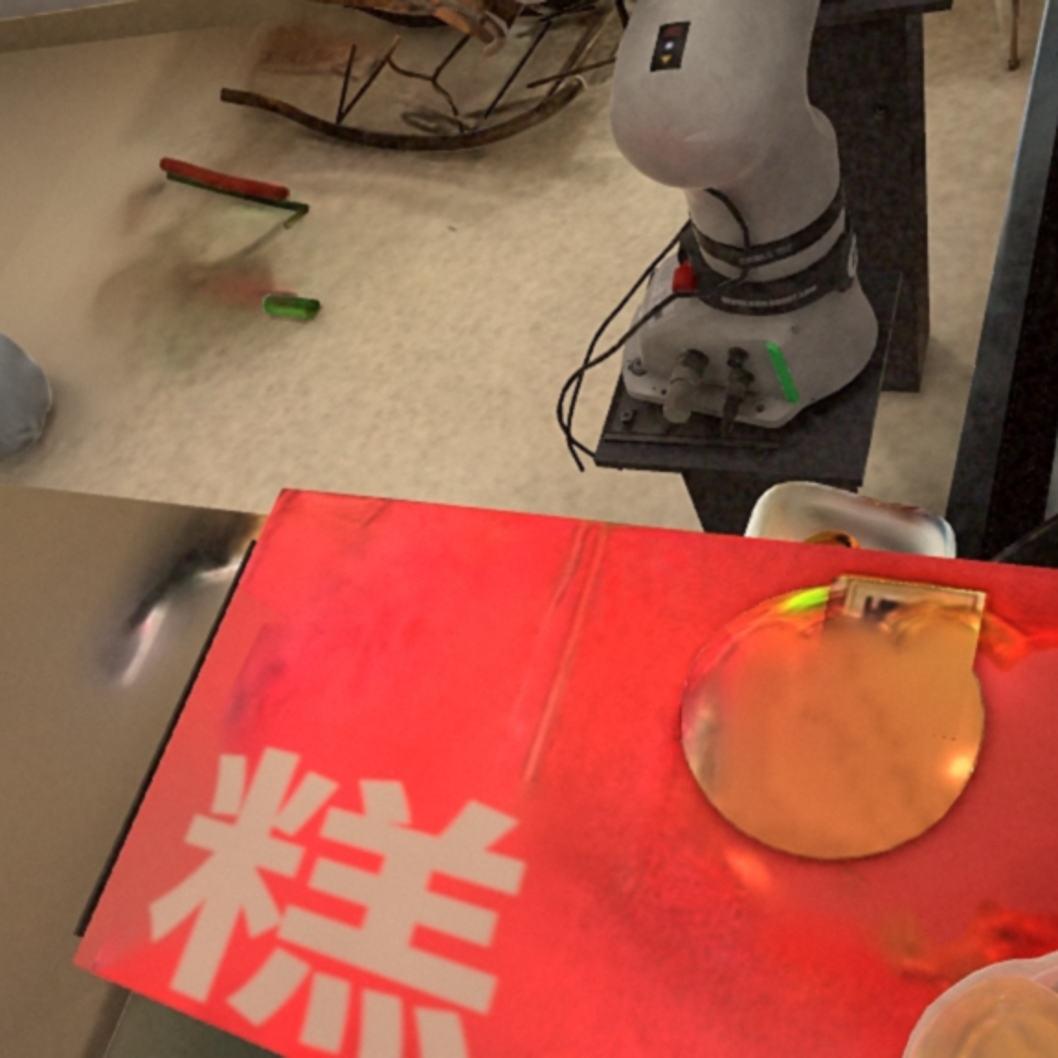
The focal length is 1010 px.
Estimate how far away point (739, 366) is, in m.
0.842
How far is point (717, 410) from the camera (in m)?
0.890
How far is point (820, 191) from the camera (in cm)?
71.4
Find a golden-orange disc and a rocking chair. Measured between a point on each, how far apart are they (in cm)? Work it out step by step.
Golden-orange disc: pixel (845, 744), depth ≈ 55.2 cm
Rocking chair: pixel (495, 19), depth ≈ 204.9 cm
Gap in the image plane ≈ 115.9 cm
Depth gap = 204.9 - 55.2 = 149.7 cm
Distance = √(gap in the image plane² + depth gap²) = √(115.9² + 149.7²) = 189.3 cm
